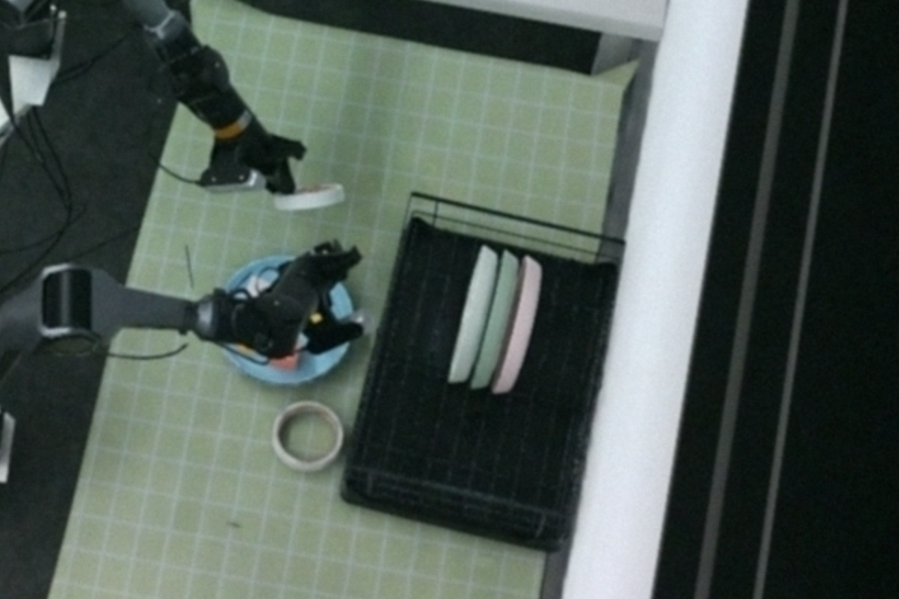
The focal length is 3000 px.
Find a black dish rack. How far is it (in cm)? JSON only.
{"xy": [479, 451], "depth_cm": 392.4}
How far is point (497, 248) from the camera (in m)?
4.04
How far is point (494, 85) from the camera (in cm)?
420.1
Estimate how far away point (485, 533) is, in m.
3.86
